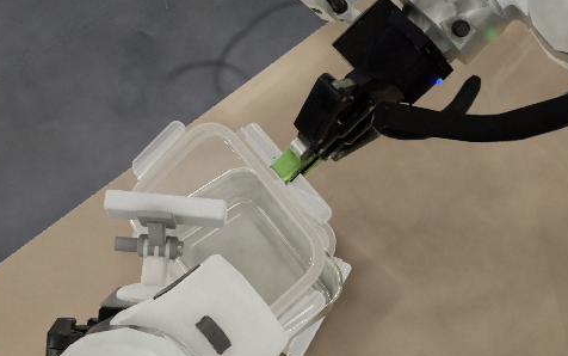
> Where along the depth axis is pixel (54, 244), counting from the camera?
98.0 centimetres
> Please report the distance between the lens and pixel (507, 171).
102.3 centimetres
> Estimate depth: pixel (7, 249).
196.6 centimetres
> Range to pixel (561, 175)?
102.0 centimetres
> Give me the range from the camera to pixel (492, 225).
98.8 centimetres
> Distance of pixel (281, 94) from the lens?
108.2 centimetres
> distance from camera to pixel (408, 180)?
101.8 centimetres
